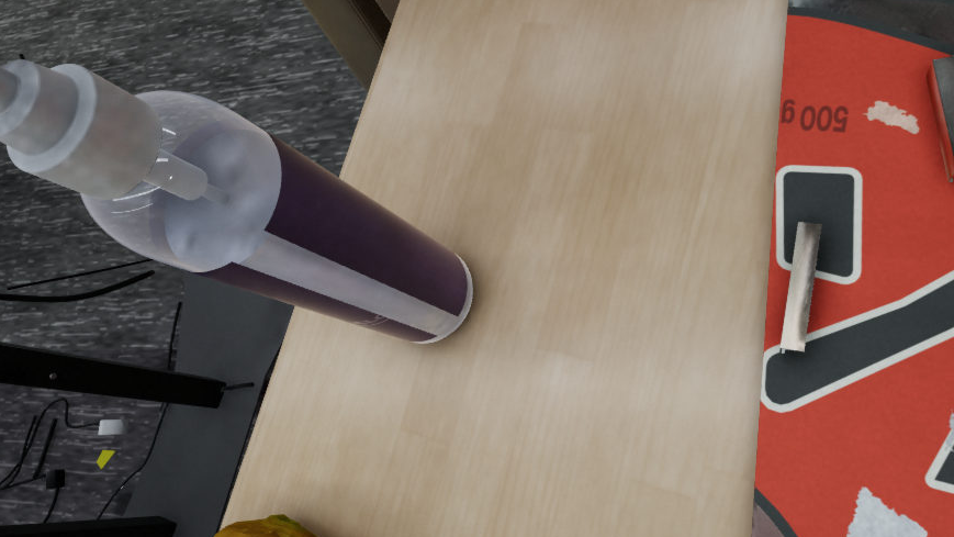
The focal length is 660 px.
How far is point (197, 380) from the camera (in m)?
1.17
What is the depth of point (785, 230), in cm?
25.7
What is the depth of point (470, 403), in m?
0.28
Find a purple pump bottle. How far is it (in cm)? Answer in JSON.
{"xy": [279, 232], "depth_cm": 17.9}
